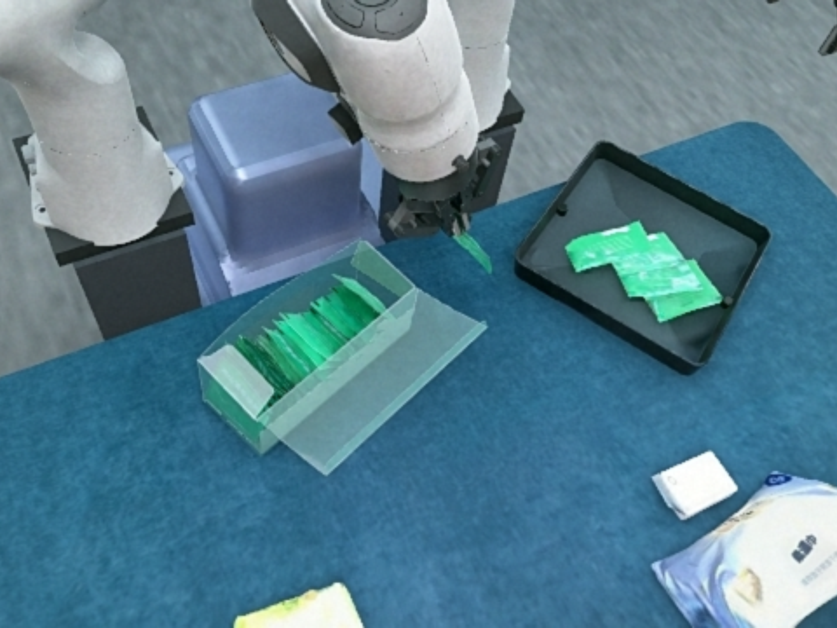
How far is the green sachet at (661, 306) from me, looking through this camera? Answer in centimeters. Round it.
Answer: 108
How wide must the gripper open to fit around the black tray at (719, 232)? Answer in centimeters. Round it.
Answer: 28
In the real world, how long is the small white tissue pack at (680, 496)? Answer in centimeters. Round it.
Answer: 8
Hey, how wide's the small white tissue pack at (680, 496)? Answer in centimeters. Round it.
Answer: 5
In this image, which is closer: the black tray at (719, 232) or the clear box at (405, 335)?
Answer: clear box
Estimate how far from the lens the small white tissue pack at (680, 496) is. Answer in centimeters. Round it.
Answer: 93
